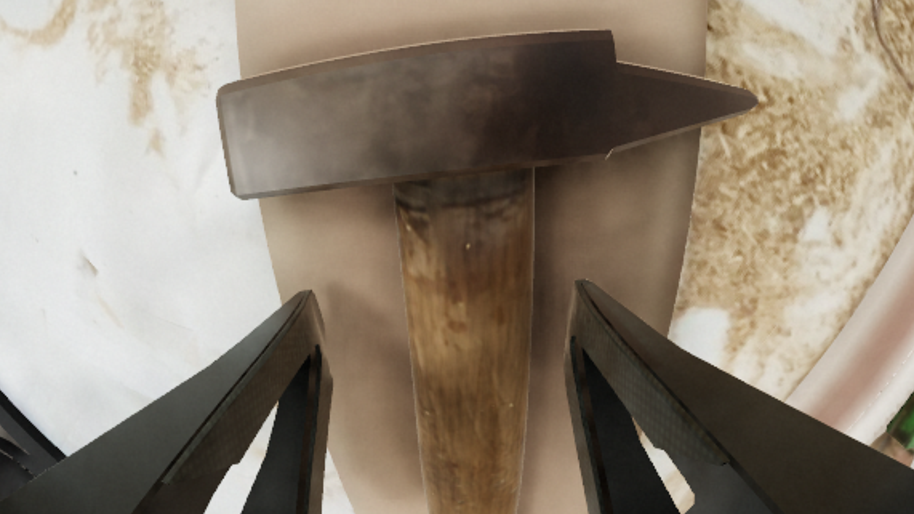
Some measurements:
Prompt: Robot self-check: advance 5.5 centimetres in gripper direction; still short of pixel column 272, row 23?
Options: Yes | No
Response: No

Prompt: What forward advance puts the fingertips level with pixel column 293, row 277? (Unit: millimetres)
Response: 13 millimetres.

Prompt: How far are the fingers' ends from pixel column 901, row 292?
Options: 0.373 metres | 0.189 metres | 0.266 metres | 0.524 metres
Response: 0.189 metres

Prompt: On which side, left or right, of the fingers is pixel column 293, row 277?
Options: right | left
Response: left

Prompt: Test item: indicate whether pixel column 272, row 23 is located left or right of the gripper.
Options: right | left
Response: left

